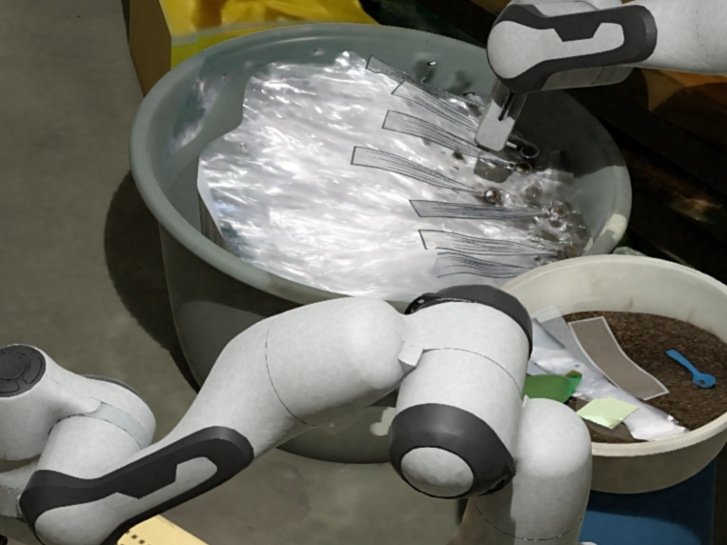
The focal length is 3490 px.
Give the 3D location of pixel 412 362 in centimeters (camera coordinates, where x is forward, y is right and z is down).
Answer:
(317.3, 4.4, 8.2)

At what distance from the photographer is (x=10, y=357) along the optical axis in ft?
11.004

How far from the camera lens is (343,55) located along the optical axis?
4220 millimetres

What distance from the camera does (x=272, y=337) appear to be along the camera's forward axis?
320.2cm

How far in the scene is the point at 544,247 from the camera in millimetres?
4051

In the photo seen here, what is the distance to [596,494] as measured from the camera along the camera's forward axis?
11.937ft

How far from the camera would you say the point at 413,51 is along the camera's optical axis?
4294 mm

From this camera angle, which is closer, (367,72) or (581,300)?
(581,300)

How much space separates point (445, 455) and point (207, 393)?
9.90 inches

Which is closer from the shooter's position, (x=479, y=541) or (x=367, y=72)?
(x=479, y=541)

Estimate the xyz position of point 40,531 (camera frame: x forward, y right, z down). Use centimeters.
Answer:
(330.6, -30.6, 24.5)

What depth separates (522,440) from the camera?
3.194m

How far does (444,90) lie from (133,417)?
3.477ft

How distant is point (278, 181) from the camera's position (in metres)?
4.064

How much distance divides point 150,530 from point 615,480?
0.499m

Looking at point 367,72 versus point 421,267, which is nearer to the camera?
point 421,267

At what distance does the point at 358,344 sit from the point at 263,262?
80.5 centimetres
